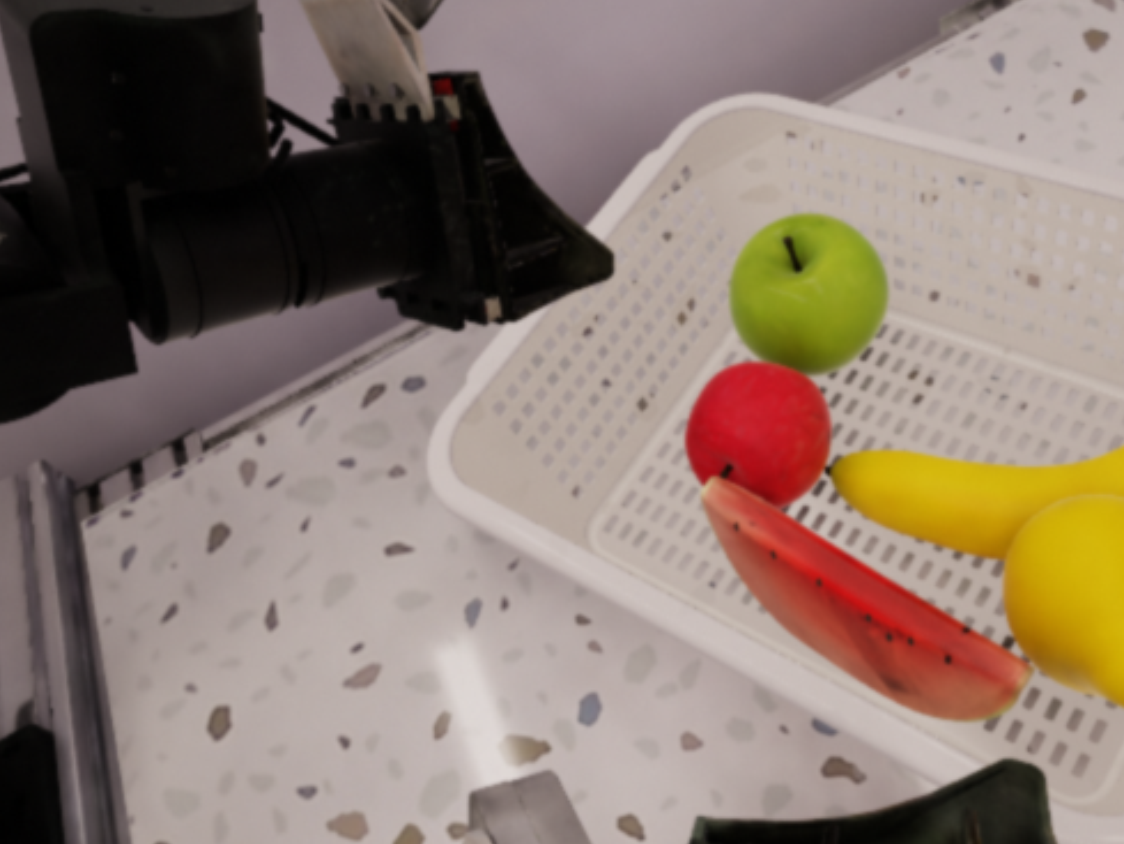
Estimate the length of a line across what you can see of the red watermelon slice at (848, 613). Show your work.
Actual span ~ 14.2 cm
Edges: (712, 529), (1006, 710)
Span in the image = sqrt((1006 - 712)**2 + (710 - 529)**2) = 345 px
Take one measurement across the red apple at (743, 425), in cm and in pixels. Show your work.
Actual span ~ 6.6 cm
Edges: (692, 409), (829, 452)
Span in the image = sqrt((829 - 692)**2 + (452 - 409)**2) = 144 px
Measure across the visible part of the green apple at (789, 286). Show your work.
Actual span ~ 7.8 cm
Edges: (733, 267), (884, 318)
Span in the image = sqrt((884 - 733)**2 + (318 - 267)**2) = 159 px
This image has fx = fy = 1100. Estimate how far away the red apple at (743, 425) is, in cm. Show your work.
Distance from the camera = focal length * actual span / span in the image = 1100 * 6.6 / 144 = 50.4 cm
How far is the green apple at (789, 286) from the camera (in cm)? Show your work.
Distance from the camera = focal length * actual span / span in the image = 1100 * 7.8 / 159 = 54.0 cm
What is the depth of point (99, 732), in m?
0.600
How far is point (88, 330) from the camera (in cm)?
34.8
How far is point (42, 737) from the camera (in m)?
0.571
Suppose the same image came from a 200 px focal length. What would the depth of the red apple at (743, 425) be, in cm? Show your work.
Distance from the camera = focal length * actual span / span in the image = 200 * 6.6 / 144 = 9.2 cm
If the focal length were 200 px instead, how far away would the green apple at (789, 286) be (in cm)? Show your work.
Distance from the camera = focal length * actual span / span in the image = 200 * 7.8 / 159 = 9.8 cm
